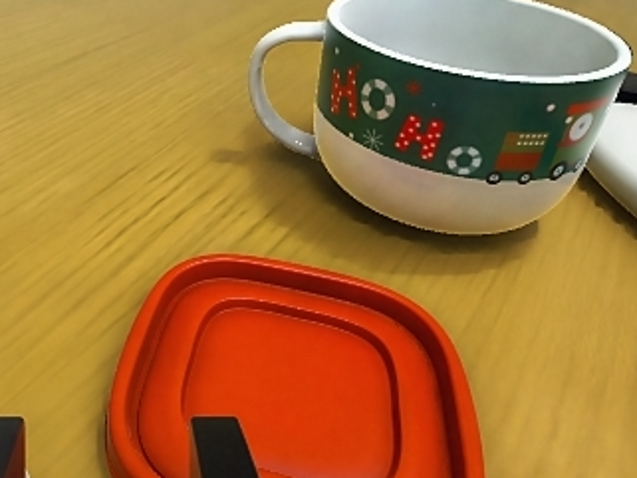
[INFO] measured depth of pixel (588,50) (mm): 320
[INFO] lens-to-mug at (399,133) distance (mm): 274
[INFO] measured depth of pixel (231,195) (mm): 320
